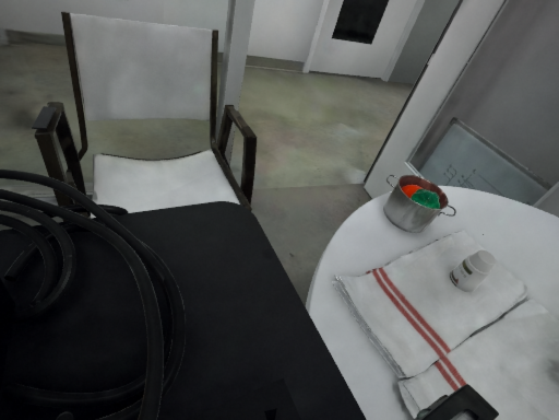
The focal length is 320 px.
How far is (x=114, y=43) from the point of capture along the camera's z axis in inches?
37.36

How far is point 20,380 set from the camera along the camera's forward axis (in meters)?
0.143

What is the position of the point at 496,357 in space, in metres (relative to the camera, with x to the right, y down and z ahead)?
(0.290, 0.197, 0.426)

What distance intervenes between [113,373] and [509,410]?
0.449m

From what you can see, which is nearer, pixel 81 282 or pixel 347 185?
pixel 81 282

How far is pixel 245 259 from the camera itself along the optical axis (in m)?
0.222

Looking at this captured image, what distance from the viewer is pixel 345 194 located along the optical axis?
72.12 inches

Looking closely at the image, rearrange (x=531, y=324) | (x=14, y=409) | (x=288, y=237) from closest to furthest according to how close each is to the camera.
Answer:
(x=14, y=409)
(x=531, y=324)
(x=288, y=237)

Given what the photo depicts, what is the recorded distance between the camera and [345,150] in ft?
7.235

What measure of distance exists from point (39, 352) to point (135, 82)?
1068 mm

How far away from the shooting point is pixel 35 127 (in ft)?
2.475

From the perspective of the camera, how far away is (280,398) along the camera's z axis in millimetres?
150

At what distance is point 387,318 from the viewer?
43.1 cm

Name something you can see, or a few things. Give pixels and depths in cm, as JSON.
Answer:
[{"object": "small white bottle", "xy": [474, 277], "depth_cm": 47.6}, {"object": "white chair", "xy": [186, 84], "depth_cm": 109.7}, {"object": "small silver pot", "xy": [416, 222], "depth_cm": 56.6}, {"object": "white towel", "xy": [415, 329], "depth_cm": 43.1}]

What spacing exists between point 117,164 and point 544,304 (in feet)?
3.722

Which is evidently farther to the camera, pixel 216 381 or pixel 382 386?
pixel 382 386

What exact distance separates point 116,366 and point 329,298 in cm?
32.8

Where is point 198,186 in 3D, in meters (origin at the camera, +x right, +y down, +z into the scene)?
(-0.263, -0.076, 1.029)
